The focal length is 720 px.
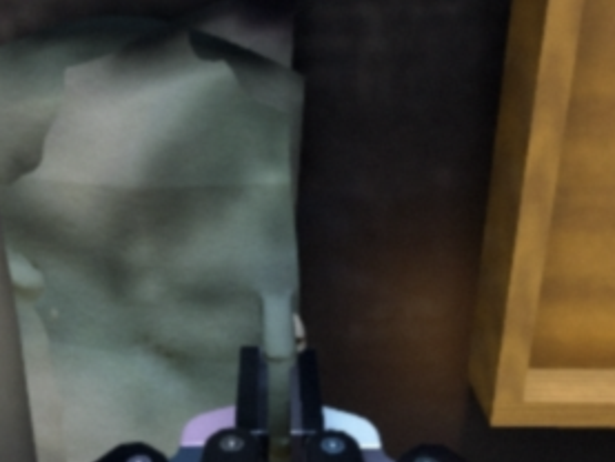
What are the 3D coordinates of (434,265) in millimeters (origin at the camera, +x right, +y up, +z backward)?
(37, -10, -214)

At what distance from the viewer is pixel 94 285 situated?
19.6cm

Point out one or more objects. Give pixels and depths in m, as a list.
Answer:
- wooden tray wall (531, 45): 0.174 m

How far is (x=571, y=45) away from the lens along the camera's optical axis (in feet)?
0.55

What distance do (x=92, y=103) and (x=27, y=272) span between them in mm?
56

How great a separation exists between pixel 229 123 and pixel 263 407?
0.07 m

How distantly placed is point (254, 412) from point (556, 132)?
9.7 centimetres

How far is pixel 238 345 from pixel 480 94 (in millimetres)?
95

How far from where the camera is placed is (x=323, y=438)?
15.2cm

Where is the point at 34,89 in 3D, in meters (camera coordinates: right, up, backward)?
(-0.071, 0.037, -0.181)

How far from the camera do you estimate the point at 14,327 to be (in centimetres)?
21.5

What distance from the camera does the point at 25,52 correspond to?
0.18 meters

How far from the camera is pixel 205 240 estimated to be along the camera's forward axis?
7.27 inches

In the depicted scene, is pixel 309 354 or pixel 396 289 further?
pixel 396 289

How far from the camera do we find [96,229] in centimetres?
18.8

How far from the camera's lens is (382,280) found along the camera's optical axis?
21.5 centimetres
